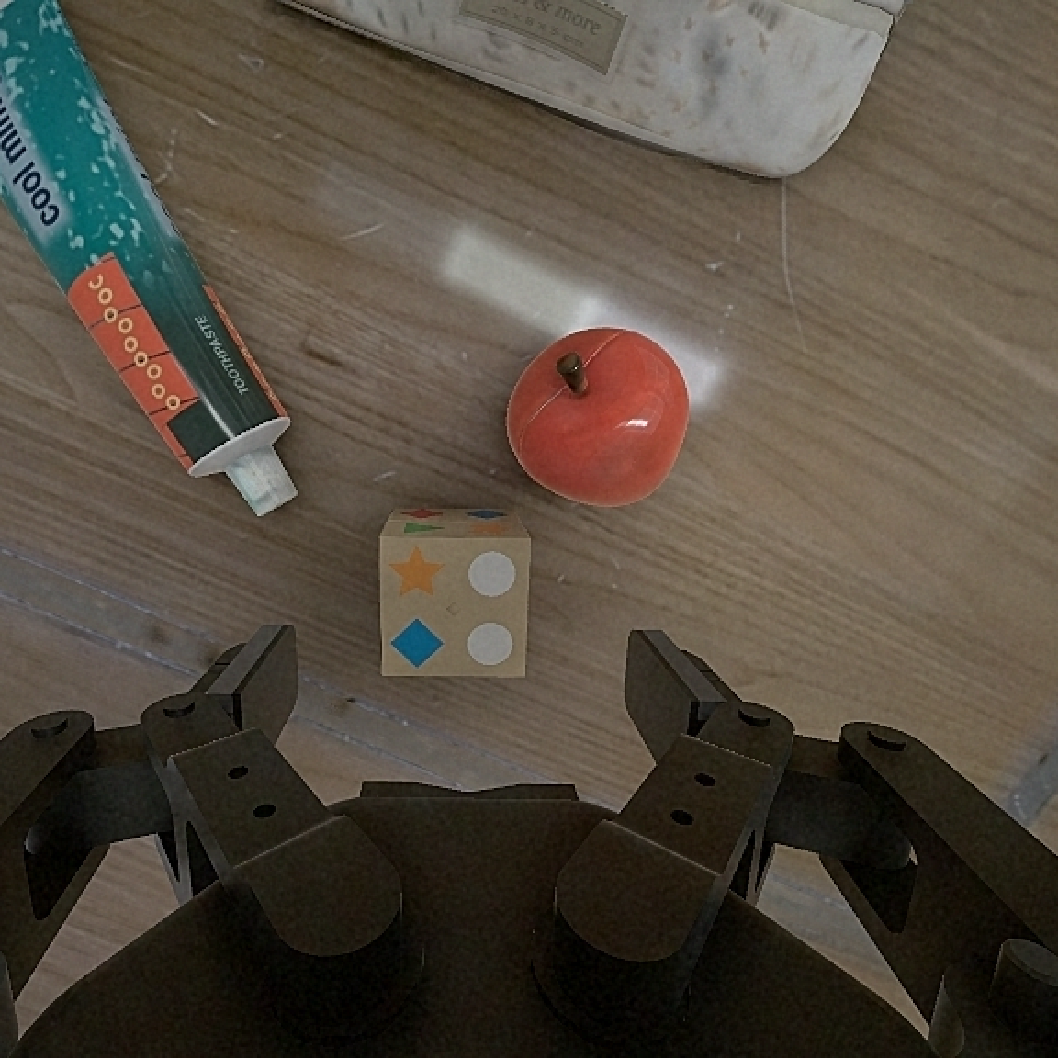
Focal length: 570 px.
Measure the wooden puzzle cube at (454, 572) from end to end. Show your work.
Actual size ≈ 6.2 cm
Opposite edges: (454, 509), (454, 675)
Size in pixels = 675 - 509 = 166 px
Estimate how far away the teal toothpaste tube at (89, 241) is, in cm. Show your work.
Actual size ≈ 4.3 cm
Opposite edges: (48, 270), (159, 195)
Size in pixels = sqrt((159 - 48)^2 + (270 - 195)^2) = 134 px
Distance = focal length * actual size / size in pixels = 570 * 4.3 / 134 = 18.3 cm
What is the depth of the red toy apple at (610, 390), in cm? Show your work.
Actual size ≈ 5.4 cm
Opposite edges: (559, 493), (639, 334)
Size in pixels = sqrt((639 - 559)^2 + (493 - 334)^2) = 178 px
Distance = focal length * actual size / size in pixels = 570 * 5.4 / 178 = 17.3 cm
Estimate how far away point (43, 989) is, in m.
0.28
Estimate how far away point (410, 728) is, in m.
0.25
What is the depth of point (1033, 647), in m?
0.24
